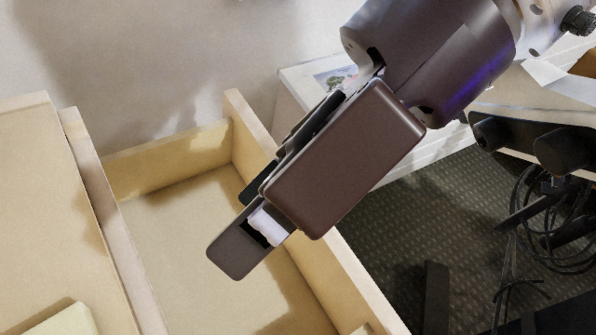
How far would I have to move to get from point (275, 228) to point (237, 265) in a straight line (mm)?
Measured in 3D, the distance from point (275, 228) to point (237, 265) is 31 mm.

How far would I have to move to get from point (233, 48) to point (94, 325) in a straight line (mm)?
Measured in 3D, the distance from point (233, 48) to point (94, 325) is 435 mm.

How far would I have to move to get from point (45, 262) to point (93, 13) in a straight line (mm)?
Measured in 3D, the distance from point (45, 262) to point (93, 13) is 297 mm.

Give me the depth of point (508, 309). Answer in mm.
The image puts point (508, 309) at a depth of 1122 mm.

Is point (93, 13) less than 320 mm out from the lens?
no

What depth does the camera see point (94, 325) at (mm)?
The camera's distance to point (94, 325) comes out to 255 mm.

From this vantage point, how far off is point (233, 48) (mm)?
The range from the camera to point (233, 48) is 570 mm.

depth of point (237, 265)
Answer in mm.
Point (237, 265) sits 162 mm from the camera.

